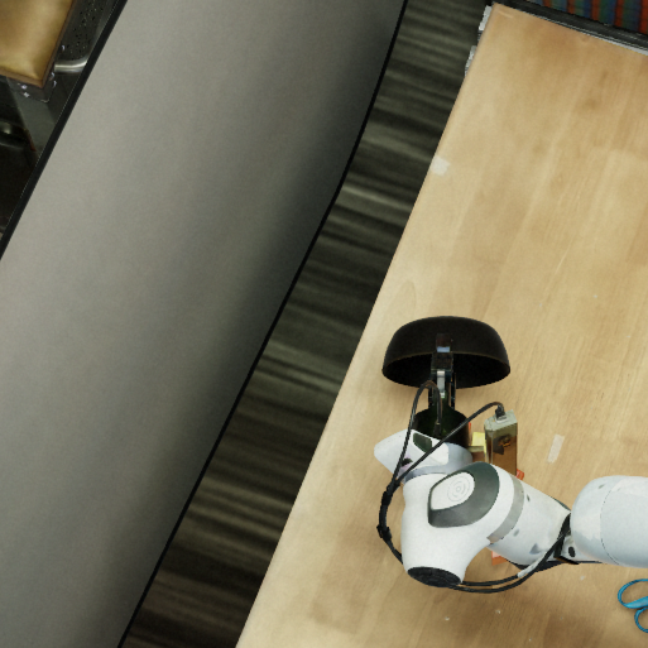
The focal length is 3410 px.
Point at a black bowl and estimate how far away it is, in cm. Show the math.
Position in the image: (479, 356)
Opposite edges: (385, 352), (506, 352)
Size in pixels = 506 - 385 = 121 px
True size: about 16.1 cm
Distance = focal length * true size / size in pixels = 3410 * 16.1 / 121 = 453.7 cm
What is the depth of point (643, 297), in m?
4.754
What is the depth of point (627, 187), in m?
4.802
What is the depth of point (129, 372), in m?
4.753
